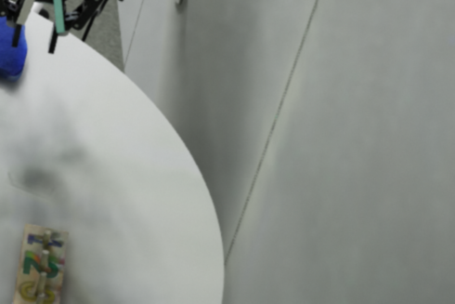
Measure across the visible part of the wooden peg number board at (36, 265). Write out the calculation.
Actual size: about 5.0 cm
Endpoints: (18, 263), (63, 270)
Size in the image = sqrt((63 - 18)^2 + (270 - 263)^2) = 46 px
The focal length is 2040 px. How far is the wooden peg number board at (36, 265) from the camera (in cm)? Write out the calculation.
Distance from the camera = focal length * actual size / size in the image = 2040 * 5.0 / 46 = 221.7 cm
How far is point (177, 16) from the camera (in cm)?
379.2
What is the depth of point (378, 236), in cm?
249.7
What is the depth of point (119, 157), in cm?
239.7
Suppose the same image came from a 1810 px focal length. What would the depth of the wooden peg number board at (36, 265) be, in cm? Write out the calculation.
Distance from the camera = focal length * actual size / size in the image = 1810 * 5.0 / 46 = 196.7 cm
